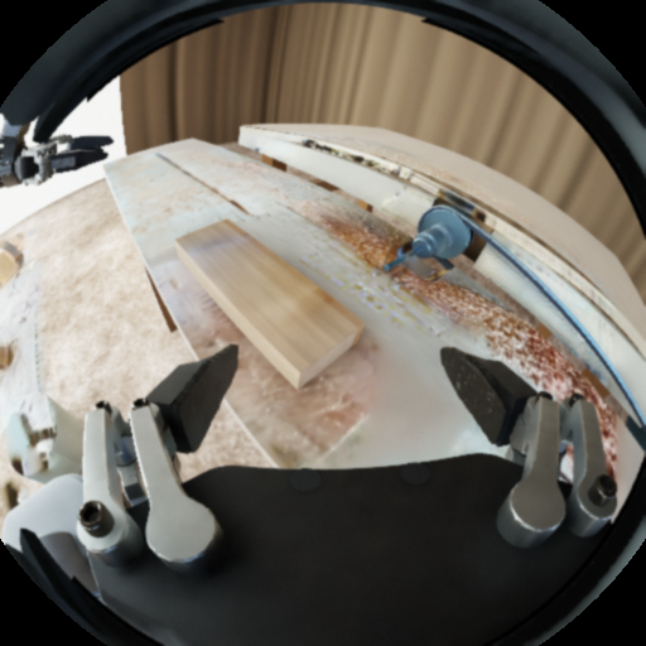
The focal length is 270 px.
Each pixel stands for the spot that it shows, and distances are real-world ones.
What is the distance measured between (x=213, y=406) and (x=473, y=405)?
9.8 cm

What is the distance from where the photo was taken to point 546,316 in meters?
0.365

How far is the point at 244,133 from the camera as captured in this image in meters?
0.746

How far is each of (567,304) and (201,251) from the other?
22.36 inches

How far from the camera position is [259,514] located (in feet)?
0.115

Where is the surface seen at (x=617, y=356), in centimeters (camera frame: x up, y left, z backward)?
(-6.0, -52.7, -26.5)

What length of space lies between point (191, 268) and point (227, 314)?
0.086 m

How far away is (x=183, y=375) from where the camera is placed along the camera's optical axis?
0.083 metres

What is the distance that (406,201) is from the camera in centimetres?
48.7

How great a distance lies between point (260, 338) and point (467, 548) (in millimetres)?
211

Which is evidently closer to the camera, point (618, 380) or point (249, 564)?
point (249, 564)

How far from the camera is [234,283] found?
0.251 meters

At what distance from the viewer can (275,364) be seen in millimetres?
226

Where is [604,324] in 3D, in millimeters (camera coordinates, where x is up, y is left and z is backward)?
(-3, -485, -276)

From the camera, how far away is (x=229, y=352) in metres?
0.110

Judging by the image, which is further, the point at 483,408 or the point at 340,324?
the point at 340,324

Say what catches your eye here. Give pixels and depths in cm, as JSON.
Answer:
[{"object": "machine table", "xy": [331, 165], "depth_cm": 57.5}, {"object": "light brown wood plank", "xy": [288, 311], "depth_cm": 23.7}, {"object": "blue-grey pulley", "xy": [449, 239], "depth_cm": 39.7}]
